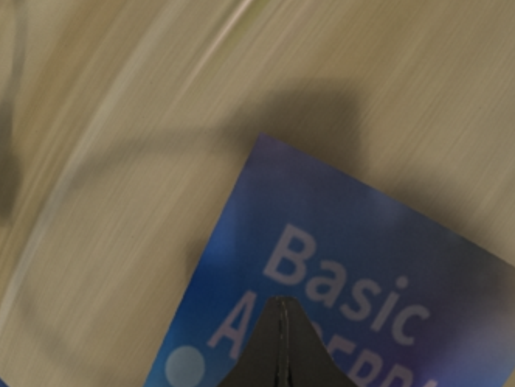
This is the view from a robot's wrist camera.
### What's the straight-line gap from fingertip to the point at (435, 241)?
3.5 inches

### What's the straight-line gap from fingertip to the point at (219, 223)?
3.0 inches

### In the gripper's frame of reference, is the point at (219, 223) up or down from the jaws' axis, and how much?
0.6 inches down

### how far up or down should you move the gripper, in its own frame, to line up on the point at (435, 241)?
0.6 inches down

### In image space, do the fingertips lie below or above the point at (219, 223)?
below

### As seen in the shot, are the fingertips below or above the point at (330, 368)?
above

